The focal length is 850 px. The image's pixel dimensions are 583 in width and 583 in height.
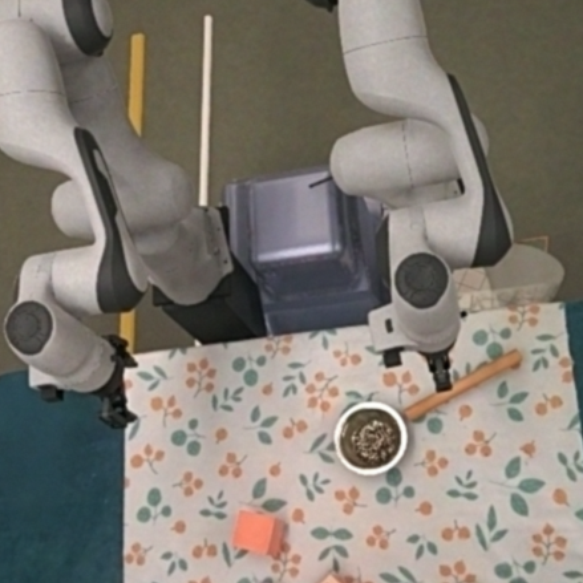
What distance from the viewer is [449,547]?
1506 mm

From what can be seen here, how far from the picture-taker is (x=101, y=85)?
1.399 metres

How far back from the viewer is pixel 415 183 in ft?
4.601

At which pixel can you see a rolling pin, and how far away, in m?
(469, 380), 1.583 m

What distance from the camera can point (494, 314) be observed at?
1.644m

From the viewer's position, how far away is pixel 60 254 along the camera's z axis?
3.955 ft

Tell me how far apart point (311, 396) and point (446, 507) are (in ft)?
1.117

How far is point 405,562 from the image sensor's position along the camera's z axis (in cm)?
151.6

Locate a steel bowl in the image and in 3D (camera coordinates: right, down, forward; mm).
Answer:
(364, 412), at (138, 229, 1602)

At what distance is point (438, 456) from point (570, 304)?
382mm

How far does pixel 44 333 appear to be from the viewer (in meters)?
1.122

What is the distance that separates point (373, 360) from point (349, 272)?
0.252 m

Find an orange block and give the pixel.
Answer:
(259, 527)

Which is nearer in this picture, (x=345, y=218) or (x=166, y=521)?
(x=166, y=521)

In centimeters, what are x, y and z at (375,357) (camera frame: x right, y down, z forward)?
(16.4, 13.1, 167.0)

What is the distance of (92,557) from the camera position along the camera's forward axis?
1667mm

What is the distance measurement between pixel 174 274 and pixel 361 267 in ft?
1.398

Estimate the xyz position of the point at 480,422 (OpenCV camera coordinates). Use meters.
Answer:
(0.352, 0.245, 1.575)

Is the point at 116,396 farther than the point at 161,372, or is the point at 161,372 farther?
the point at 161,372

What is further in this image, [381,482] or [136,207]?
[381,482]
